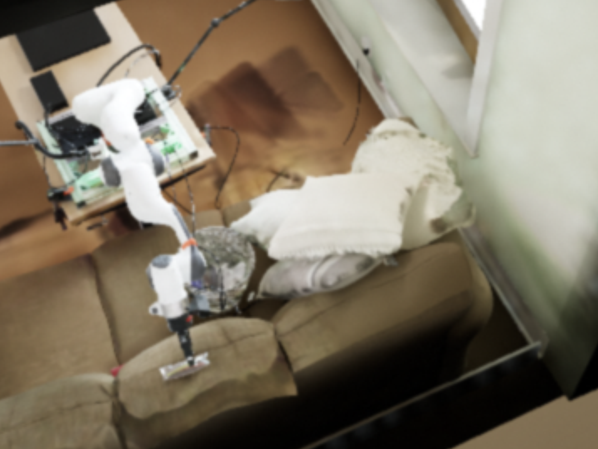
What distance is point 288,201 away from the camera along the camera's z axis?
329.9cm

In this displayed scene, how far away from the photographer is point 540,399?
3.582 meters

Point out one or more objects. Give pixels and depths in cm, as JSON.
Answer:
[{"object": "couch", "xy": [27, 448], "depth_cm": 267.9}, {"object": "grey striped pillow", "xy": [310, 275], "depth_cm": 298.2}, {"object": "large cream pillow", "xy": [317, 220], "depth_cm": 298.7}]

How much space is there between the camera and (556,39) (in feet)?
8.775

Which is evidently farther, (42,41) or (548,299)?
(42,41)

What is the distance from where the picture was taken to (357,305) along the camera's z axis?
2.894 m

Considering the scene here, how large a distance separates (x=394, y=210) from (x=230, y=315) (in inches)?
31.43

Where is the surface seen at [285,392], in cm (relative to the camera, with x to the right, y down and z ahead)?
(-4.3, 53.6, 283.3)

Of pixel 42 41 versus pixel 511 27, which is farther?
pixel 42 41

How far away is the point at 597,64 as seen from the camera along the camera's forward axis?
2.519 m

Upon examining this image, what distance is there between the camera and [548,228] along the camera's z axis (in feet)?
10.472

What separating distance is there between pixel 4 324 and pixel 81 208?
1.706 ft

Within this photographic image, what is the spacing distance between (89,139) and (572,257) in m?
1.865

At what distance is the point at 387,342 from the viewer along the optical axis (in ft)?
9.848

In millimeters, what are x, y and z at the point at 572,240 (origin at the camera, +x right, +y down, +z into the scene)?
(943, 55, 3053)

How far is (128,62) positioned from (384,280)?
5.117 feet

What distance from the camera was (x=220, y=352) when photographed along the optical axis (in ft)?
9.274

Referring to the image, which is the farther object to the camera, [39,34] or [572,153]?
[39,34]
